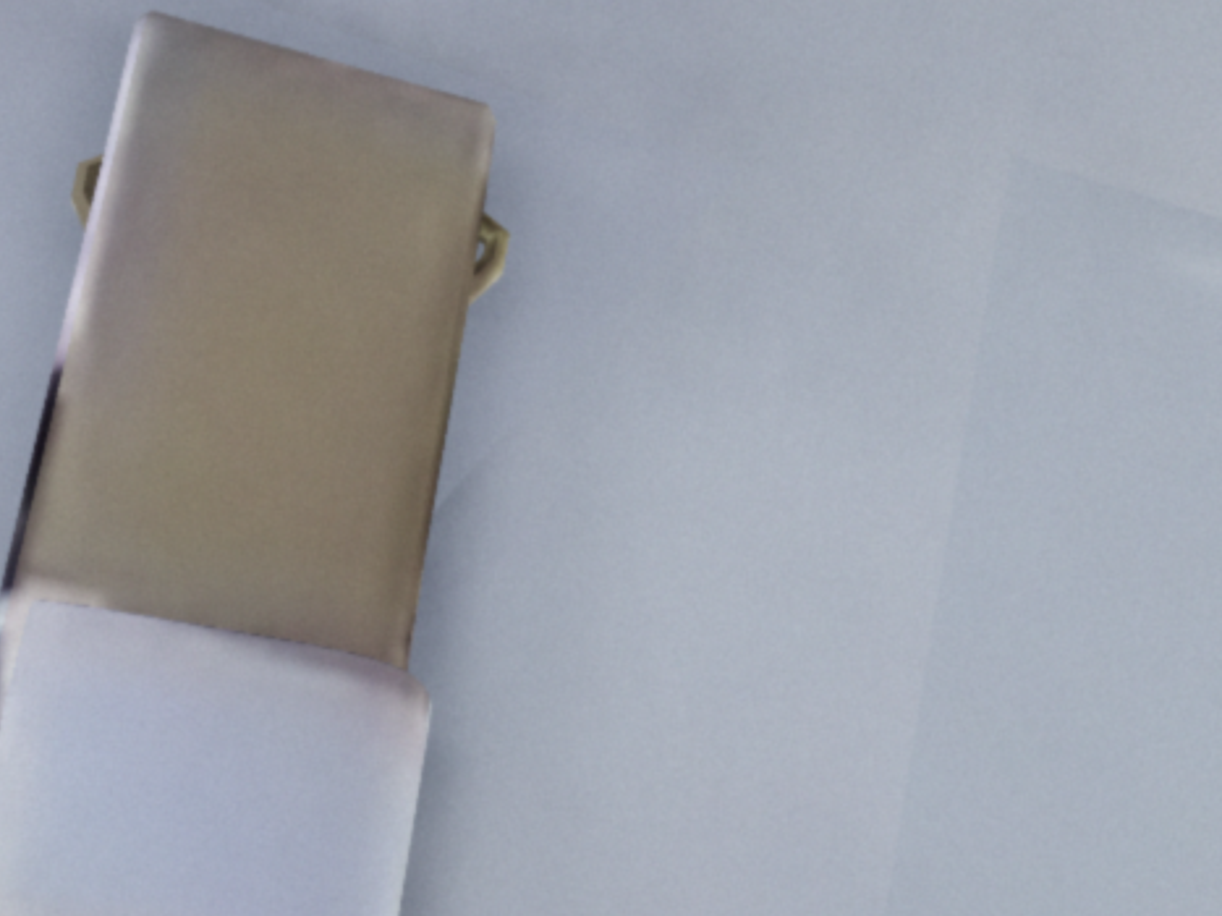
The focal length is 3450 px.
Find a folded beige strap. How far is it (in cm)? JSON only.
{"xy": [242, 247], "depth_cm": 39.8}
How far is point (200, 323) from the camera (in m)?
0.392
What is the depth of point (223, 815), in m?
0.361
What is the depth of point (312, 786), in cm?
36.3
